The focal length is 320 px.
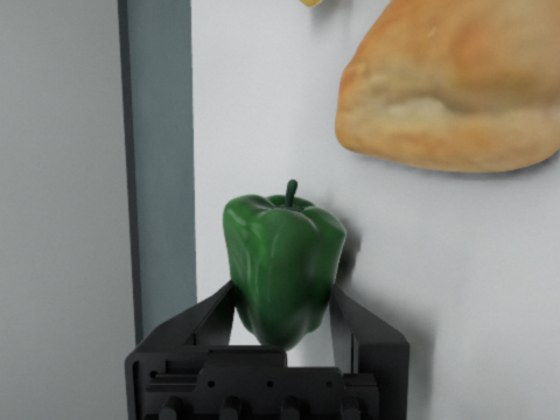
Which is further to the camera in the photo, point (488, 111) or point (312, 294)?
point (312, 294)

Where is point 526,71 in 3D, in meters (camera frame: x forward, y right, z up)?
(0.098, 0.079, 0.044)

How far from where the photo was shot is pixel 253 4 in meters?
0.266

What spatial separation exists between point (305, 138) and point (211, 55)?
0.564 ft

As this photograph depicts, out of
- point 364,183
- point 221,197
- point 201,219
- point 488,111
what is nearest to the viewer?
point 488,111

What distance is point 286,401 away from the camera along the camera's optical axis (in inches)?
4.20

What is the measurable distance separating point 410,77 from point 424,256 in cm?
8.8

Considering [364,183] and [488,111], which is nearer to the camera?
[488,111]

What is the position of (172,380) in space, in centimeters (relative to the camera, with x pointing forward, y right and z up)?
(11.7, -3.8, -6.1)

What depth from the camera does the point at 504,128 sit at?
0.355 ft

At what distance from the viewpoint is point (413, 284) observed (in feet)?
0.552

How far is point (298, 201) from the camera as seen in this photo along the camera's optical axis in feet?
0.647

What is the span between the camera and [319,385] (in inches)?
4.25

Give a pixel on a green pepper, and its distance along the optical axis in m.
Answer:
(292, 272), 0.154 m

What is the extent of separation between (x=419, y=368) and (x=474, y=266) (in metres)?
0.067

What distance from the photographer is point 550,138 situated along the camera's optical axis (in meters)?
0.102

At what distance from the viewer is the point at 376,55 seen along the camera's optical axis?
139mm

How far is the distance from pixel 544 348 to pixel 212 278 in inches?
12.22
